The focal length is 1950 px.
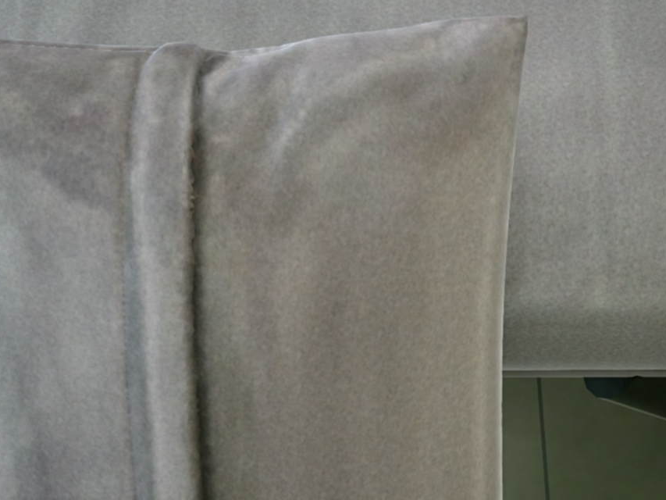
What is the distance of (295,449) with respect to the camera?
812 mm

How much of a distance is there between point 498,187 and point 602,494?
462mm

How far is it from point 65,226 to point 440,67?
0.167 m

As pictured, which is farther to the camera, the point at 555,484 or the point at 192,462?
the point at 555,484

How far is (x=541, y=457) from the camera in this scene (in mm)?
1261

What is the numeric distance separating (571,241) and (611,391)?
16.4 centimetres

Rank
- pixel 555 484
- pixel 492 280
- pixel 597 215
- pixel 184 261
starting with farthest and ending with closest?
1. pixel 555 484
2. pixel 597 215
3. pixel 492 280
4. pixel 184 261

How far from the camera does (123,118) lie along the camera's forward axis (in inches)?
30.87

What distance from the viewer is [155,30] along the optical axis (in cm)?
95.9

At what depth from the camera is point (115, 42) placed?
0.955 meters

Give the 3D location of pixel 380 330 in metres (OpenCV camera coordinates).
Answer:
(0.020, 0.033, 0.804)

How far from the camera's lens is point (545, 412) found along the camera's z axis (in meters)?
1.284

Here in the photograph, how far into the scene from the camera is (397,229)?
0.796 m

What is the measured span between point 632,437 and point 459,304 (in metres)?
0.479

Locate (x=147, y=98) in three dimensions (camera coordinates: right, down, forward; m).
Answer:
(-0.074, -0.061, 0.785)

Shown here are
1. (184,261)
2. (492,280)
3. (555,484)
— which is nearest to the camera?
(184,261)

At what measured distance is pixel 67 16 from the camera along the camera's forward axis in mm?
965

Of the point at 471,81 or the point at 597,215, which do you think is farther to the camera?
the point at 597,215

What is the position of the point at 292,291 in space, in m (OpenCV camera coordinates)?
(-0.016, 0.017, 0.788)

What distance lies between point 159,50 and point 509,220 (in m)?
0.203

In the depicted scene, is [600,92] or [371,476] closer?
[371,476]

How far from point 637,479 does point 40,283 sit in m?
0.566

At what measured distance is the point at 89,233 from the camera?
0.785 meters
